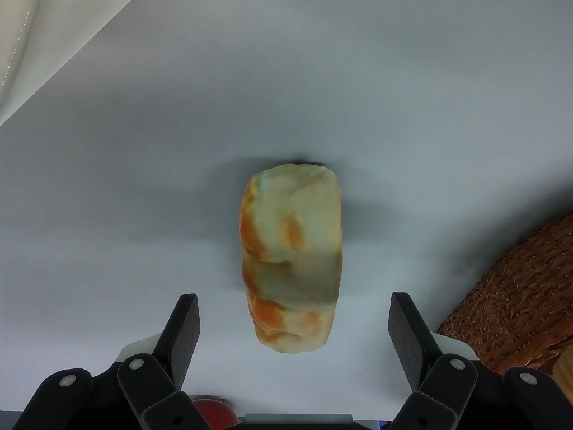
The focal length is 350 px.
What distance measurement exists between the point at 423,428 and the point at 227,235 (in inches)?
6.06

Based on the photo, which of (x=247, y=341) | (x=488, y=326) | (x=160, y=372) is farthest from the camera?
(x=247, y=341)

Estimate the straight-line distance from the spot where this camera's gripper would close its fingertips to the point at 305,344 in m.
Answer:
0.04

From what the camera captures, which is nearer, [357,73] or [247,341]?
[357,73]

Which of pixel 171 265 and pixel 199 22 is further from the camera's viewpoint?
pixel 171 265

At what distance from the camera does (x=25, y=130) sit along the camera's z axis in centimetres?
16.9

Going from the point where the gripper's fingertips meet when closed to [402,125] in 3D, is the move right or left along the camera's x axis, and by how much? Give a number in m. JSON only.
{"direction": "right", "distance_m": 0.053}

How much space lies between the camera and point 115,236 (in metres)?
0.22

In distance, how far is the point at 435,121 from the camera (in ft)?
0.54

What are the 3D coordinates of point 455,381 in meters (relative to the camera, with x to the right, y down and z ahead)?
(0.050, 0.049, 0.103)

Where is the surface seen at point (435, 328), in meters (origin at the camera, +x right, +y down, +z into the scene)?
(0.124, 0.095, 0.288)

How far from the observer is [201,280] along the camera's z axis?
0.805 feet

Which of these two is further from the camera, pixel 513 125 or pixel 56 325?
pixel 56 325

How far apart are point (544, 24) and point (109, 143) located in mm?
200

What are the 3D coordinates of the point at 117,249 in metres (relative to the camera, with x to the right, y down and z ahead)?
(-0.109, 0.022, 0.224)

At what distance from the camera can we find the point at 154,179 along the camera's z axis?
18.8 cm

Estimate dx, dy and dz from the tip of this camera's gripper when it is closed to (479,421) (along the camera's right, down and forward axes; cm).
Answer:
(5.6, 2.5, -6.1)

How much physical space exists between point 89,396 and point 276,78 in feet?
0.45

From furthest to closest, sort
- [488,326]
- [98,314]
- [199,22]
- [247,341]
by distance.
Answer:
[247,341]
[98,314]
[488,326]
[199,22]

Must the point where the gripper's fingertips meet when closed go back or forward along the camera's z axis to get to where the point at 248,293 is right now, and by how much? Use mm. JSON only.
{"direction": "forward", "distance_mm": 26}

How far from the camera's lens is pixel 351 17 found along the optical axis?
13.7cm

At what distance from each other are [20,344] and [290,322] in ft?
0.89

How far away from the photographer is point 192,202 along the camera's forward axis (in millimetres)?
199

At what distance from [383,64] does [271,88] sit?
5.0cm

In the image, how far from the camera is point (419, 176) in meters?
0.19

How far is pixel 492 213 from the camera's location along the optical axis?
0.671 feet
